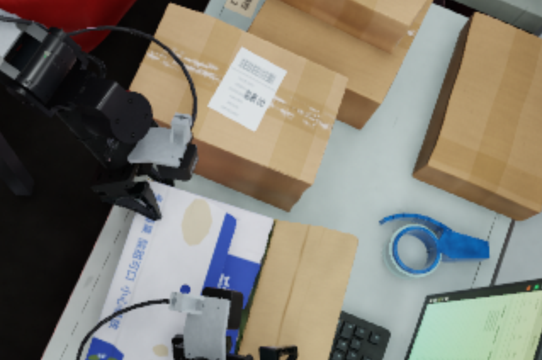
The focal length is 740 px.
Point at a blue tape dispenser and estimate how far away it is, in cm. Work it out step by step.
Location: (466, 248)
Edges: (382, 249), (478, 238)
Size in pixels = √((478 - 382)² + (249 - 238)²) = 97 px
Actual size ≈ 14.8 cm
Depth = focal length × actual size / size in pixels = 740 × 14.8 / 97 = 112.9 cm
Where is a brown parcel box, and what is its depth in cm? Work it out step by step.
Location: (519, 97)
Edges: (473, 202), (530, 34)
Size in pixels = √((530 - 473)² + (202 - 34)²) = 177 px
Actual size ≈ 28.8 cm
Depth = focal length × actual size / size in pixels = 740 × 28.8 / 177 = 120.4 cm
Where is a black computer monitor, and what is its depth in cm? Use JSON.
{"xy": [454, 359], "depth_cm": 90.7}
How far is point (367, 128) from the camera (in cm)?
122.0
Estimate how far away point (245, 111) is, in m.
1.012
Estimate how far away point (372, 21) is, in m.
1.049
